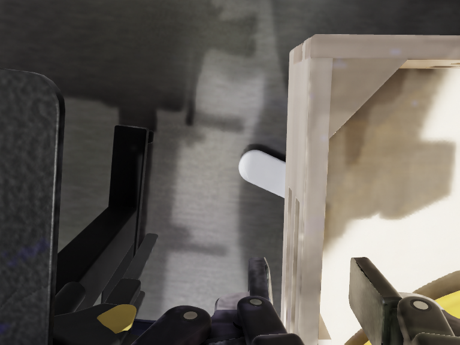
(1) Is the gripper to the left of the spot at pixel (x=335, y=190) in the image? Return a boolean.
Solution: true
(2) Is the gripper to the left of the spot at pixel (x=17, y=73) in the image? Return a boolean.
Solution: false
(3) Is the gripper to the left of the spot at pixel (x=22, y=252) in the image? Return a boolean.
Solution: false
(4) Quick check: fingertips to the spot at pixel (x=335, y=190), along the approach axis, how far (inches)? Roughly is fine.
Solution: 2 inches
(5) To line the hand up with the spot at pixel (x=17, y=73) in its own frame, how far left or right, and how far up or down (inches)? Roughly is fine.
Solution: left 5 inches and up 3 inches
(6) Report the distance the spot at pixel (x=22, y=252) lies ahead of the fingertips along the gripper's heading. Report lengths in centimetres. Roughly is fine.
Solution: 3 centimetres
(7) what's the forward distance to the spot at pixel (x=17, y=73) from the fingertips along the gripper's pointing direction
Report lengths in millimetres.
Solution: 35 millimetres
